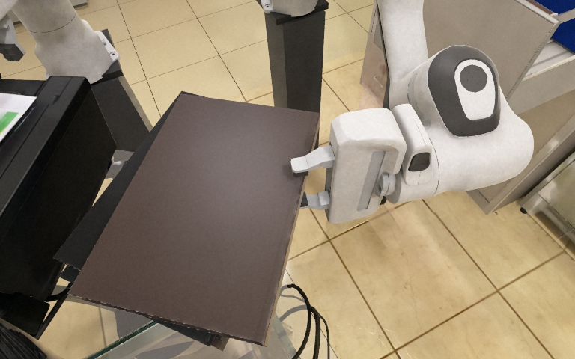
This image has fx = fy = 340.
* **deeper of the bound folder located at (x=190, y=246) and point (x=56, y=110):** Point (x=56, y=110).
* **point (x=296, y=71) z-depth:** 112.7 centimetres.
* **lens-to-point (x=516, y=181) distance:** 122.9 centimetres.
